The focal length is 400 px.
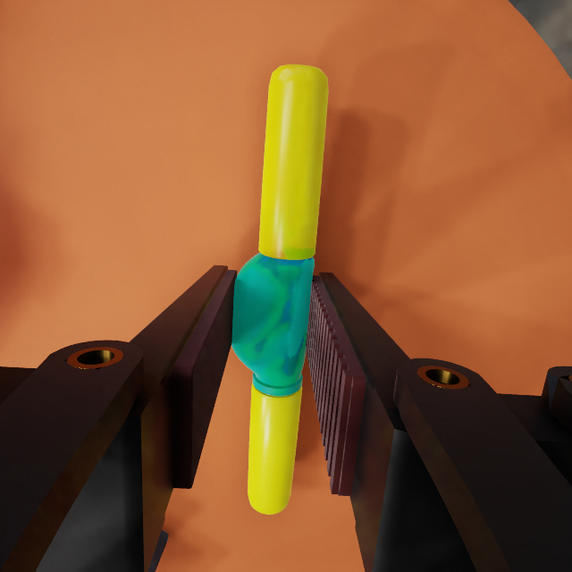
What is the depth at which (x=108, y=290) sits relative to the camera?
139mm

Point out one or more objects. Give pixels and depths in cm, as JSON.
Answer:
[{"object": "yellow tool cap", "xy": [268, 433], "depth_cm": 12.8}]

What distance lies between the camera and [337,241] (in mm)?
136

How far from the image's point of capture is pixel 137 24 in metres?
0.122

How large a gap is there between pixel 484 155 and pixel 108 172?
0.123 m

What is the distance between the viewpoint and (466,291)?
142 millimetres

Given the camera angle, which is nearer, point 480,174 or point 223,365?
point 223,365

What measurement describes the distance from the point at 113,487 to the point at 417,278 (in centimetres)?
11.7

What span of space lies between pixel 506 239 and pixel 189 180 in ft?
0.359

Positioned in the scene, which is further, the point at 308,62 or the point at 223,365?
the point at 308,62

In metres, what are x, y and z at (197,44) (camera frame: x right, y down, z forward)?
(-0.027, -0.074, 0.123)

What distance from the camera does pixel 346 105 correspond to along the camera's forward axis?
4.98 inches

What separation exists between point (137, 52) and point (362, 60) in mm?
69

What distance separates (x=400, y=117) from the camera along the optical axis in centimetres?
12.8

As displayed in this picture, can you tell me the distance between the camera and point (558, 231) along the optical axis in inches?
5.60

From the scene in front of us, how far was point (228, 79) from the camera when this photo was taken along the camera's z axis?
0.125 metres

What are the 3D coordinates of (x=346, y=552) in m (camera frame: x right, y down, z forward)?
(0.026, 0.115, 0.173)

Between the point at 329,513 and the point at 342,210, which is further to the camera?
the point at 329,513
